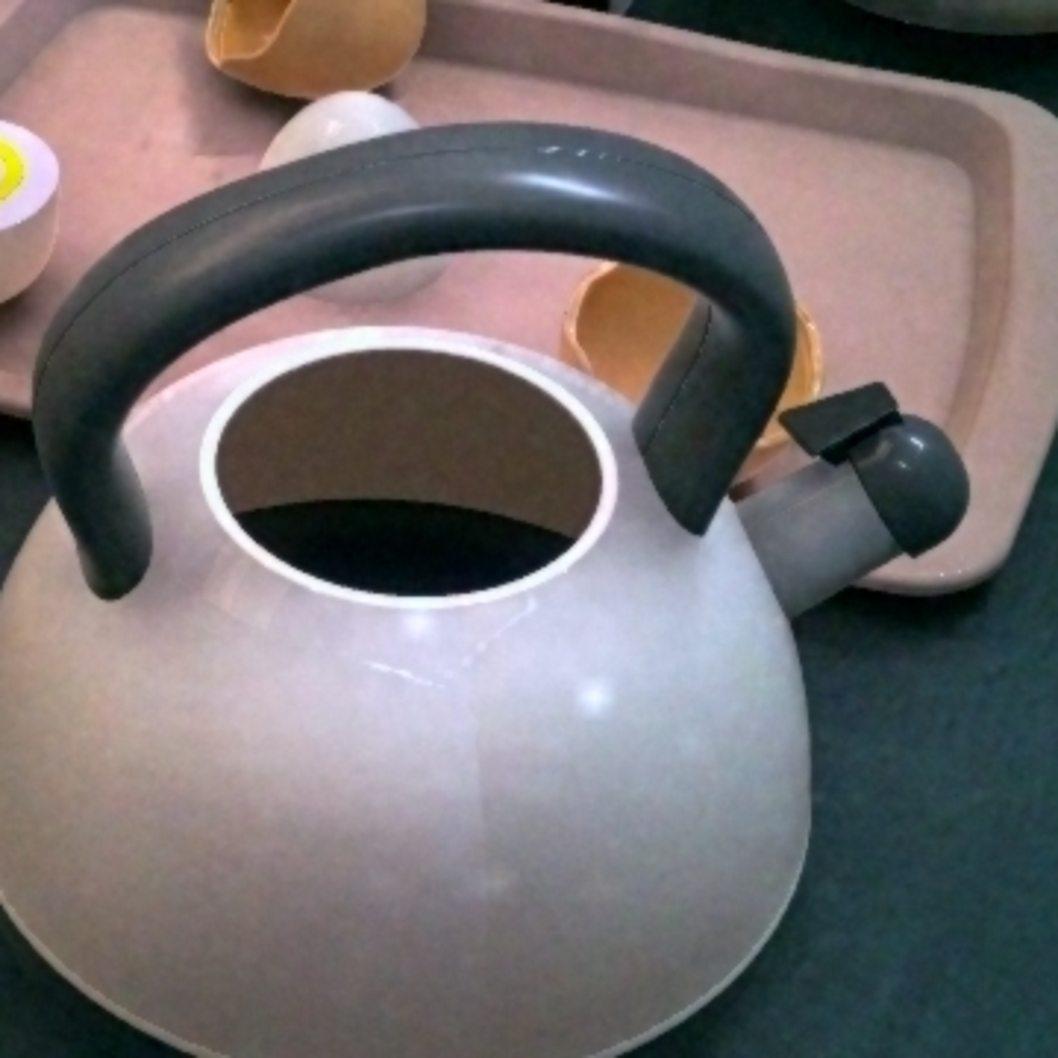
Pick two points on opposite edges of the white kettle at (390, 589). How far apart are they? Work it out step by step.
Actual span ~ 11.9 cm
Edges: (2, 589), (842, 589)
Apparent span = 842 - 2 = 840 px
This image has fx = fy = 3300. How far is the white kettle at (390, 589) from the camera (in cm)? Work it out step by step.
Distance from the camera = focal length * actual span / apparent span = 3300 * 11.9 / 840 = 46.8 cm
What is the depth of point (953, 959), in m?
0.482
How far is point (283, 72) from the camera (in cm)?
62.2
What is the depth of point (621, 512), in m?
0.448
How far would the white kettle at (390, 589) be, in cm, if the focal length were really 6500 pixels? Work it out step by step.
Distance from the camera = focal length * actual span / apparent span = 6500 * 11.9 / 840 = 92.1 cm
